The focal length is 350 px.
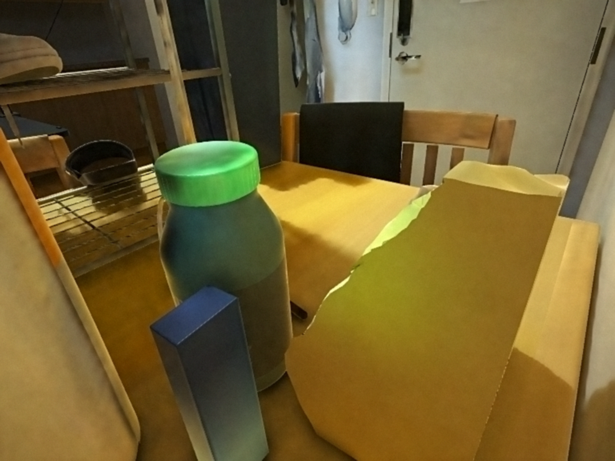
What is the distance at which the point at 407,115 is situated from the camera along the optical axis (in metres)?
0.76

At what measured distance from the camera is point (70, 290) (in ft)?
0.61

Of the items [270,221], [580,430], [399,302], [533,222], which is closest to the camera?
[533,222]

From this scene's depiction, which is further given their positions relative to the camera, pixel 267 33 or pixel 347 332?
pixel 267 33

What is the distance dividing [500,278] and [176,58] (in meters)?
0.37

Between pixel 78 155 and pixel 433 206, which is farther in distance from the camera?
pixel 78 155

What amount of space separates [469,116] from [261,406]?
0.67m

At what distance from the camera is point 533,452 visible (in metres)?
0.24

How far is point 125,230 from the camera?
559 mm

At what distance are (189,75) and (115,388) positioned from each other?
1.308 ft

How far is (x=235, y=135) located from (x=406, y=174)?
42.8 cm

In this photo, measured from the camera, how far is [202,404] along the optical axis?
18.2 centimetres

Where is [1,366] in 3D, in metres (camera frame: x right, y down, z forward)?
(-0.131, 0.058, 0.149)

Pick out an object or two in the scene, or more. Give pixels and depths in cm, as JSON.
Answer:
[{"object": "shoe rack", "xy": [18, 94], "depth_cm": 34.5}, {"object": "small blue carton", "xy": [204, 352], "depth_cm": 17.5}, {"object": "black slide sandal", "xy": [107, 146], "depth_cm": 73.9}, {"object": "brown paper bag", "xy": [392, 382], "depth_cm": 18.0}]

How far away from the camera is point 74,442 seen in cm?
18.9

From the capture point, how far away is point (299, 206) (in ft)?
1.97

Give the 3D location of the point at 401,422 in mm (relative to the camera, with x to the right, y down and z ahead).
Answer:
(52, 106, 192)

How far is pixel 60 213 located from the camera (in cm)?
63.1
